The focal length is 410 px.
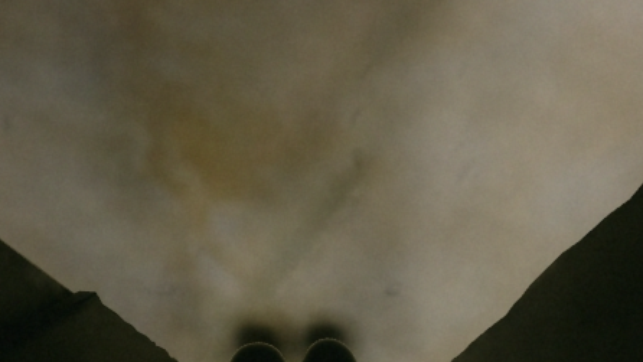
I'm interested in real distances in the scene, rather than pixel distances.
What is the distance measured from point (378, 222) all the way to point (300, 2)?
41 millimetres

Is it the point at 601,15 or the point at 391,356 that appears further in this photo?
the point at 391,356

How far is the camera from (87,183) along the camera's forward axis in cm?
7.4

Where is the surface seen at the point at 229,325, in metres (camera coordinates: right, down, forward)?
(-0.019, 0.030, 0.085)

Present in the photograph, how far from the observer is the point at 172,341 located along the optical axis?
0.086 m

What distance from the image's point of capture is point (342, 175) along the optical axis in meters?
0.075

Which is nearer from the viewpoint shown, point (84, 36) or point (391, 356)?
point (84, 36)

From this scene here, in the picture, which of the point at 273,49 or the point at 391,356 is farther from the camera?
the point at 391,356

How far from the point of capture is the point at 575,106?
0.234 feet

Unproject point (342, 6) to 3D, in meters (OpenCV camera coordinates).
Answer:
(0.003, -0.028, 0.066)

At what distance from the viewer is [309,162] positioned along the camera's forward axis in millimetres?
74

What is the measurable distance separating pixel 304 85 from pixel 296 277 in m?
0.038

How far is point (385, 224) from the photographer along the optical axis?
78 millimetres

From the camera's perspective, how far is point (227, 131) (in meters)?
0.072

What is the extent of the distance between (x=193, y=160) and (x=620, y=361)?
6.5 centimetres

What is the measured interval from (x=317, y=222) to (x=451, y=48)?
0.039 meters

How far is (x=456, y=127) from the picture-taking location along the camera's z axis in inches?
2.84

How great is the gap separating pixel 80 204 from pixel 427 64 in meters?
0.067

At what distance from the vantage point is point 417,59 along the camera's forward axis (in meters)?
0.068

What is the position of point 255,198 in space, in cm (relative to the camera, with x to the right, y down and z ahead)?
(-1.2, 0.3, 7.6)

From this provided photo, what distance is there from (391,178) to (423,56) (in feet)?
0.071
